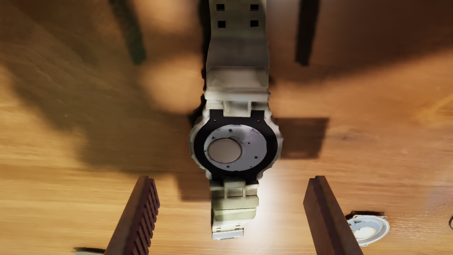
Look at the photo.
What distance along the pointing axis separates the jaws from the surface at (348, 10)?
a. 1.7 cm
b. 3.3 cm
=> b
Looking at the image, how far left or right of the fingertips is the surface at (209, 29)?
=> 1.1 cm left
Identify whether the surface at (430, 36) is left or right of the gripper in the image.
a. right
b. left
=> a
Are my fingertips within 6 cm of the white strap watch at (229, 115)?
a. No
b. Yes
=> b
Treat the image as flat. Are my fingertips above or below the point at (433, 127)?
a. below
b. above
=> a
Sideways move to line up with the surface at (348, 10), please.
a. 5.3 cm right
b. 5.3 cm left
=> a
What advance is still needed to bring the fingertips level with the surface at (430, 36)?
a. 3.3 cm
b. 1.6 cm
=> a
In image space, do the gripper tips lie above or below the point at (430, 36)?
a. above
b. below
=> b
